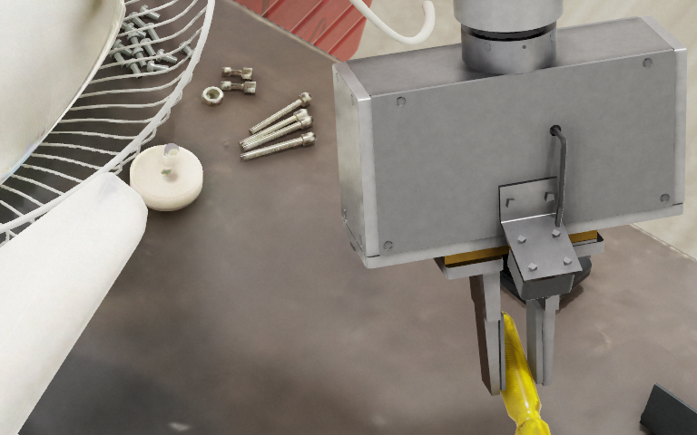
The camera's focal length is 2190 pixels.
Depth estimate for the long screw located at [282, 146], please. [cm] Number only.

126.3

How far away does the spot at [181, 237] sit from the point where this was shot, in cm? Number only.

122.2

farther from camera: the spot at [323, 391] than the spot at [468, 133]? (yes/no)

Yes.

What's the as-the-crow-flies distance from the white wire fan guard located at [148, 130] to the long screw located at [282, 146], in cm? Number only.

13.2

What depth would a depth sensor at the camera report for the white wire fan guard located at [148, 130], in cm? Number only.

114.9

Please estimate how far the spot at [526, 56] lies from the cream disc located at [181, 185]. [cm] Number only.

33.5

